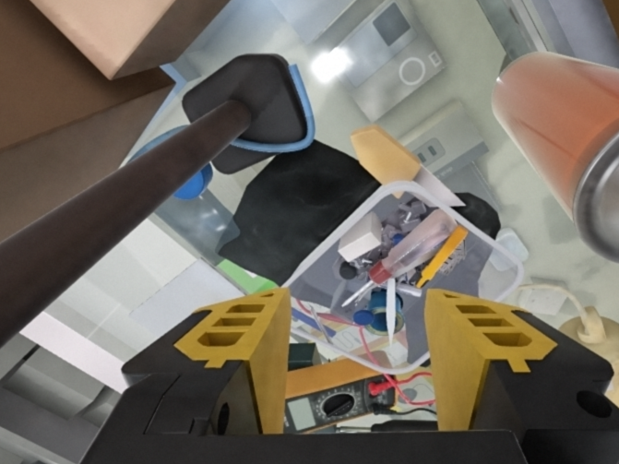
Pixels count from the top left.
Prompt: Would the gripper still be short of the pale pink screwdriver handle at x=413, y=250 after advancing 7 cm in the direction it points? Answer in JSON.
Response: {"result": true}

Prompt: Left or right of the claw is the pale pink screwdriver handle at x=413, y=250? Answer in JSON.
Response: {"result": "right"}

Prompt: Nearer to the end effector: the point at x=577, y=41 or the point at x=331, y=389? Answer in JSON.
Response: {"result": "point at x=577, y=41"}

Prompt: What's the forward offset of the point at x=358, y=198 from the fingertips along the tool axis in cm? Answer in JSON.
Response: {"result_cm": 16.9}

Prompt: Sideways move to line up with the point at x=358, y=198, please. In cm, please. Answer in JSON. Use signs: + is right.
Response: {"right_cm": 0.5}

